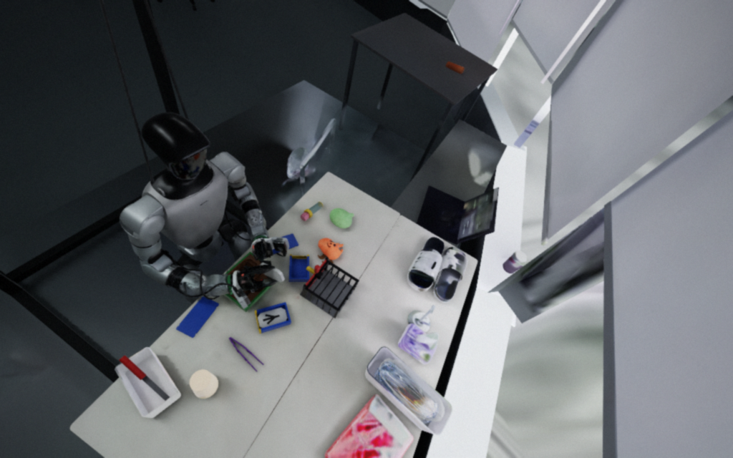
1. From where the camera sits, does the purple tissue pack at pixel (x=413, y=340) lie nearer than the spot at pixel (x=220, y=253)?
yes
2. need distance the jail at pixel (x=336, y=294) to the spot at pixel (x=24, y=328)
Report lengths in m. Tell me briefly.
Approximately 1.608 m.
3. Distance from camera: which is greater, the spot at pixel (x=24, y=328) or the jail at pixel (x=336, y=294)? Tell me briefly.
The spot at pixel (x=24, y=328).
